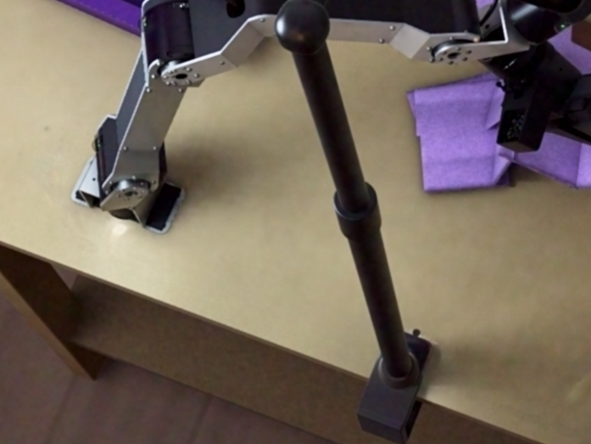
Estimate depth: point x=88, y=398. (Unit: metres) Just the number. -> 2.61
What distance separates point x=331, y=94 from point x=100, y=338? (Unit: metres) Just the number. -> 1.42
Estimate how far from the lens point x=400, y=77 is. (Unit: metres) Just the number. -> 1.88
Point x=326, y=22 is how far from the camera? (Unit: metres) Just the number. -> 0.98
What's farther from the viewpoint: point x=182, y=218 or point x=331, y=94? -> point x=182, y=218
